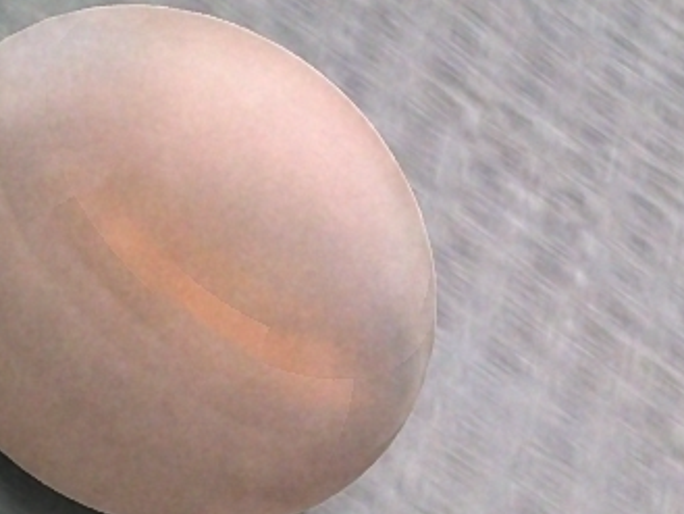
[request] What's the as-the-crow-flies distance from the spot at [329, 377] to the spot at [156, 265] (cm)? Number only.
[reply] 2.4
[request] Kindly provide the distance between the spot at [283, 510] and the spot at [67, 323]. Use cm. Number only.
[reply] 3.6
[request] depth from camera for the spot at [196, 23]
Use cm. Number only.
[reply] 48.1
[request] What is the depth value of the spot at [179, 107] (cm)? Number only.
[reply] 46.6
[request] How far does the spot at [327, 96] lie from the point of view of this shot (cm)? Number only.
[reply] 48.2
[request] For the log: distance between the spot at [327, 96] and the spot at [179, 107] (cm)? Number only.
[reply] 2.2
